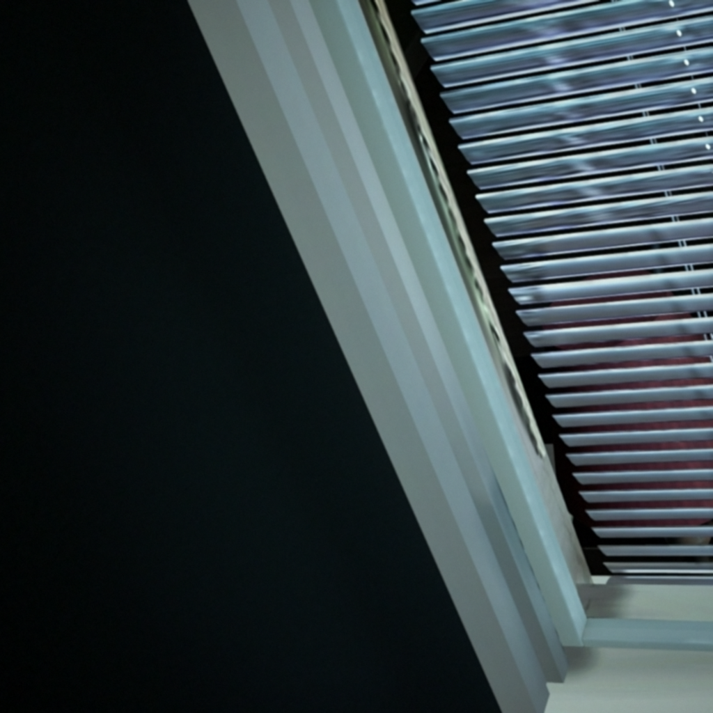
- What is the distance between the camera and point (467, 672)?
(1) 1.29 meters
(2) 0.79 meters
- (1)
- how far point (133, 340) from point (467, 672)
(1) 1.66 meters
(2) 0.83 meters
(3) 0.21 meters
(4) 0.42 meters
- (4)
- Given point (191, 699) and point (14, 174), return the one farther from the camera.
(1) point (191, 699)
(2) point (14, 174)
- (1)
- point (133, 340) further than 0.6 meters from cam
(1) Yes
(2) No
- (1)
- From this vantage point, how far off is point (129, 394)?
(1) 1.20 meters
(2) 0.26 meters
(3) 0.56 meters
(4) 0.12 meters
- (1)
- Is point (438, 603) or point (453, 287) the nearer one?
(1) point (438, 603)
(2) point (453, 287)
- (2)
